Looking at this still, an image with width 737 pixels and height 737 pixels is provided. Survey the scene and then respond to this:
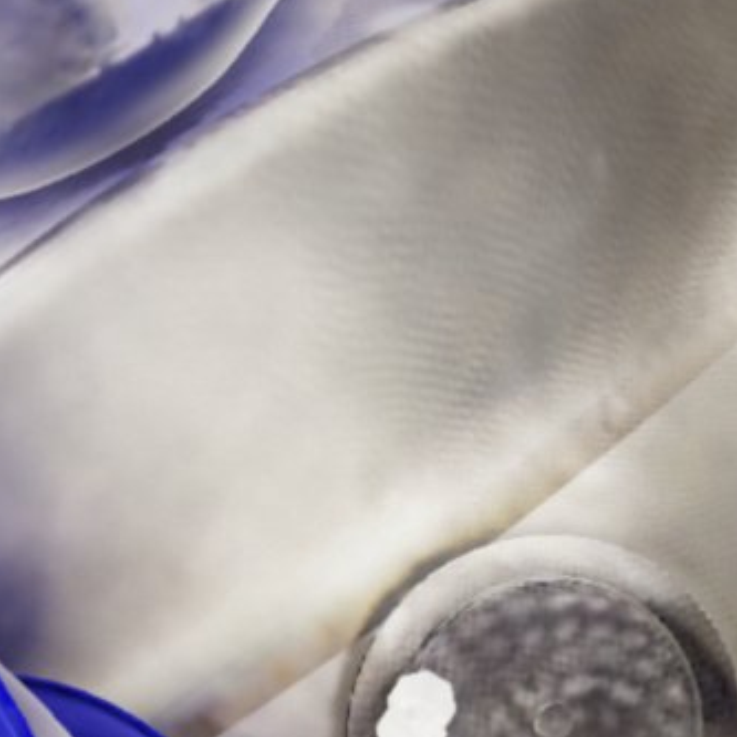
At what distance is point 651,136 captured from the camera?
5.24 inches

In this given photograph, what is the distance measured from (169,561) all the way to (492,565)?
74 mm

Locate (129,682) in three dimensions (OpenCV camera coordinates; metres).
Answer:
(-0.053, 0.069, 0.139)

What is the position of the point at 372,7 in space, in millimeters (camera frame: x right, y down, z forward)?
(2, -55, 98)

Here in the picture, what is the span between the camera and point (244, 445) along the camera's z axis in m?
0.12

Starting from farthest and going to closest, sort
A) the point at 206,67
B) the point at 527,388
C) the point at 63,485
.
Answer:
the point at 527,388 > the point at 63,485 > the point at 206,67

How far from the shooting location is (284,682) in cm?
15.0

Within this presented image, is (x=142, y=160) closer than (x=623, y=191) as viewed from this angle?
Yes

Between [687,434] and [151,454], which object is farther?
[687,434]

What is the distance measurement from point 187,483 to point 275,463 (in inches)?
0.69

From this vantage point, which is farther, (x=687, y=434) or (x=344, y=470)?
(x=687, y=434)

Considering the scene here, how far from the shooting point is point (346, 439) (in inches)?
5.24

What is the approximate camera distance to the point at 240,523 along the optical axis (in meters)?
0.13

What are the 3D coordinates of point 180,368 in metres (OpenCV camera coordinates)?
(-0.028, 0.000, 0.102)

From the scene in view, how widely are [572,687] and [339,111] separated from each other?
0.11 metres

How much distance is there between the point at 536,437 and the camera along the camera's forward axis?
169 mm

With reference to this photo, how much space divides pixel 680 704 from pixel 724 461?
67 mm

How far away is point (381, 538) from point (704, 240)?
0.373 feet

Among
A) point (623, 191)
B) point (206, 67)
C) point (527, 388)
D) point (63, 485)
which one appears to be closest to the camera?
point (206, 67)

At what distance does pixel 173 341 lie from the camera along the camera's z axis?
0.324ft

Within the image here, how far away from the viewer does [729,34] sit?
0.13 meters

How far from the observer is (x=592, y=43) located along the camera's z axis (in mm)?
111

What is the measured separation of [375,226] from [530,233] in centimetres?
3.6
